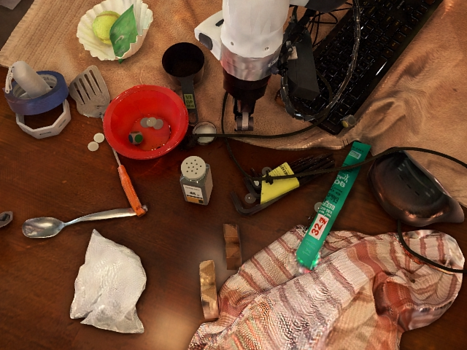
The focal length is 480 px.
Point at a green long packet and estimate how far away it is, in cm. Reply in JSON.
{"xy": [344, 181], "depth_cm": 81.7}
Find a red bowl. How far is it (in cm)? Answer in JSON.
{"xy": [122, 114], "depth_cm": 87.5}
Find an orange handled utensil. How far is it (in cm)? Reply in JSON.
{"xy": [98, 106], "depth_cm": 90.6}
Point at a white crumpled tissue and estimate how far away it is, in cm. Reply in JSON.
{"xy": [106, 286], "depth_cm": 75.6}
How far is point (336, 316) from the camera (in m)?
0.655
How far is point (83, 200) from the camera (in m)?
0.838
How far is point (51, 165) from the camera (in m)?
0.867
